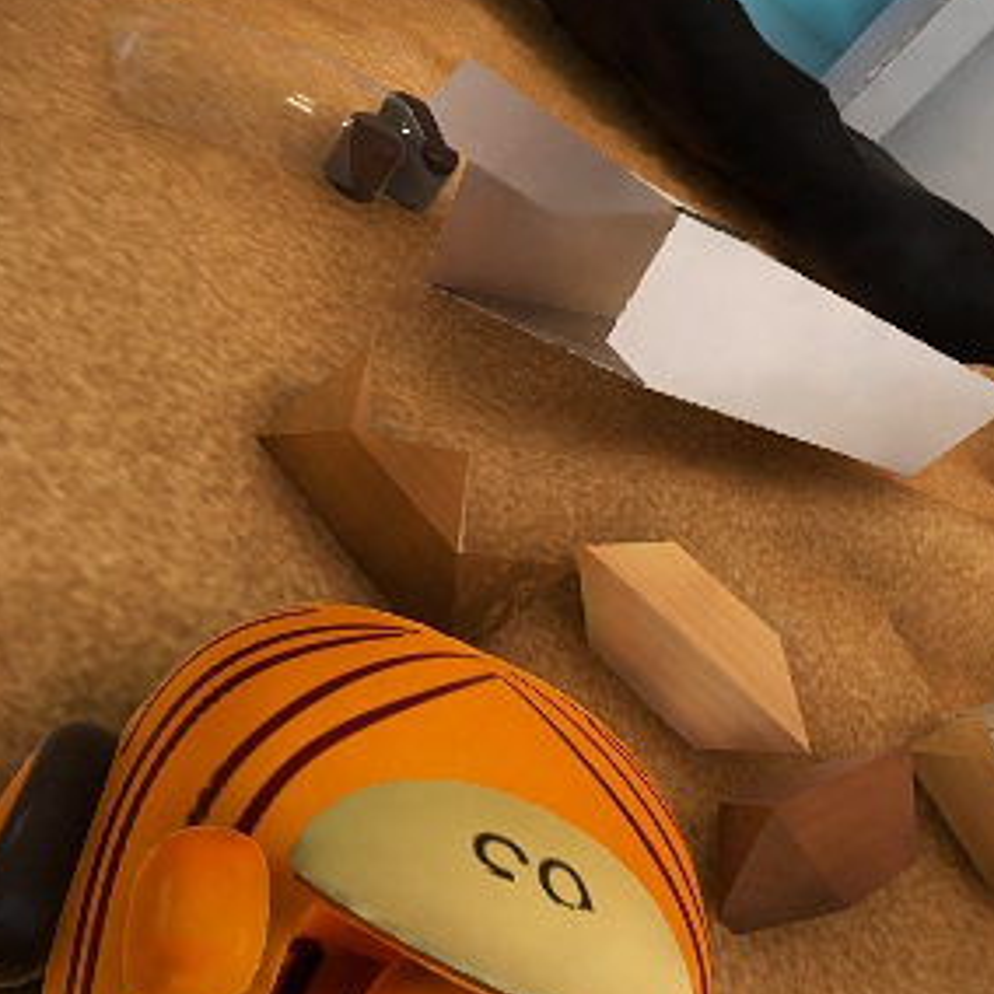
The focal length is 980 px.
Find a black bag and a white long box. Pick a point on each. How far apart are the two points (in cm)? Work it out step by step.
Black bag: at (729, 99), depth ~ 39.2 cm
White long box: at (589, 222), depth ~ 25.8 cm
Offset in the image plane ~ 9.8 cm
Depth offset = 39.2 - 25.8 = 13.4 cm
Distance = sqrt(offset in the image plane**2 + depth offset**2) = sqrt(9.8**2 + 13.4**2) = 16.6 cm
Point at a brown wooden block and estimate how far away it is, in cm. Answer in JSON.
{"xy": [978, 810], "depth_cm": 24.0}
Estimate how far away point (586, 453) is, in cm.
24.9
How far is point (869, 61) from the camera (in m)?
1.685
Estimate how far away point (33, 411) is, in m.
0.168
